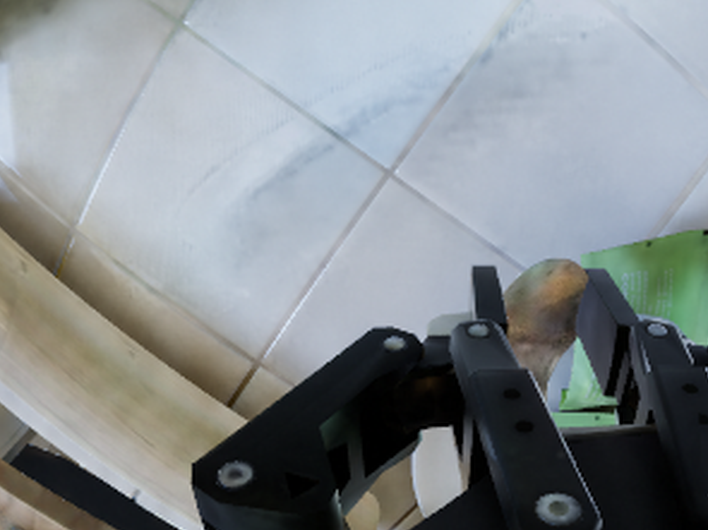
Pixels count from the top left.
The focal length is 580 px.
How far away does the spot at 217,372 sit from the point where this was shot? [centimetres] Answer: About 27.8 cm.
What's the z-distance of the spot at 651,56 from the camera? [centimetres] Answer: About 20.5 cm.
What's the range from the camera to the rolling pin @ 75,375? [centimetres] Answer: About 22.7 cm.
Judging from the image, how far is the rolling pin @ 75,375 from the spot at 286,346? [centimetres] Answer: About 9.8 cm.
What distance separates the spot at 238,195 from the camera? [centimetres] Answer: About 24.6 cm.
What's the camera depth reading for the spot at 138,205? [centimetres] Answer: About 25.3 cm.
